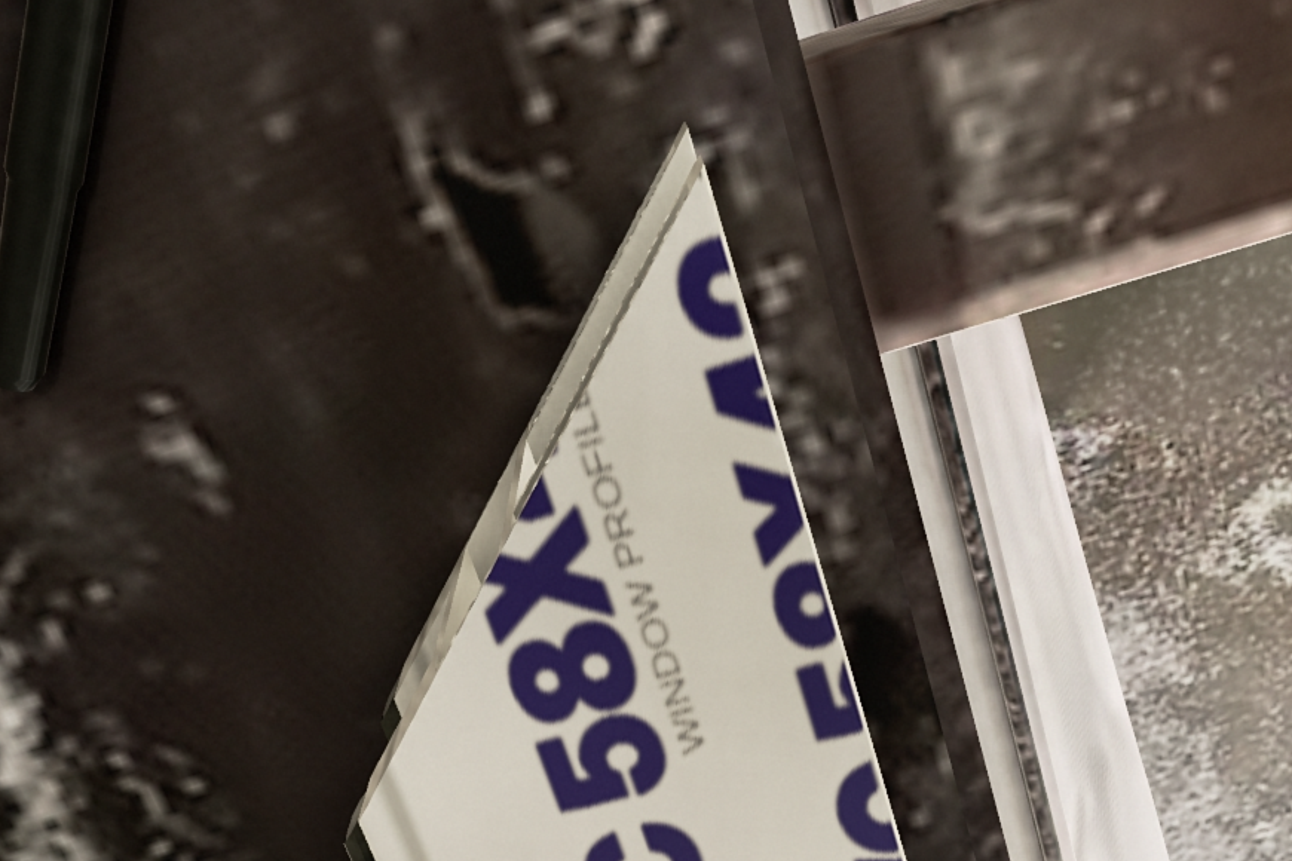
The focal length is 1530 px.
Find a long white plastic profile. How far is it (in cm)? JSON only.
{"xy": [568, 713], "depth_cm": 16.1}
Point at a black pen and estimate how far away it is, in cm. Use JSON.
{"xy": [58, 39], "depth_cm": 16.8}
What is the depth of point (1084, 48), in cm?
19.2
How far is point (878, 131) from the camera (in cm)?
19.6
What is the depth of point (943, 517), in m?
0.55
